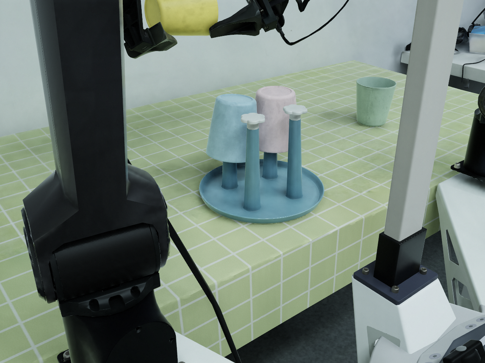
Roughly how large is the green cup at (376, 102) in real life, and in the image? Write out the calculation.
True size ≈ 10.4 cm
Edges: (376, 76), (376, 126)
Size in the image = 126 - 76 = 50 px
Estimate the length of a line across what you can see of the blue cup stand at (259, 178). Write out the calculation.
True size ≈ 14.7 cm
Edges: (245, 113), (269, 223)
Size in the image = √((269 - 245)² + (223 - 113)²) = 113 px
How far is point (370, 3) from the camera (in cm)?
138.5
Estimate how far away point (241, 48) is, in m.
1.177
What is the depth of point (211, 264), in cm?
57.6
